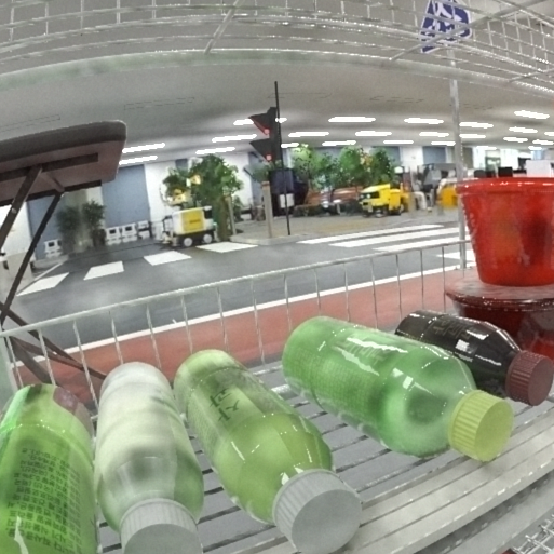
Operator: what is distance of the folding table at (56, 153) to the camera
Report lengths in m.
Robot: 0.795 metres
Operator: what is distance of the point at (285, 361) to the camera
Report lengths in m.
Robot: 0.302 metres
Operator: what is distance of the point at (234, 436) to the camera
Report lengths in m.
Robot: 0.186 metres
Operator: what is distance of the point at (57, 467) to the camera
Report lengths in m.
Robot: 0.163 metres
Operator: what is distance of the point at (296, 440) to the camera
Report lengths in m.
Robot: 0.177 metres
Operator: what is distance of the point at (468, 513) to the camera
Report lengths in m.
Robot: 0.153 metres
Operator: What is the depth value of the point at (254, 458) in m?
Robot: 0.172 metres
Operator: Say the depth of the point at (410, 502). Report lengths in m.
Robot: 0.178 metres
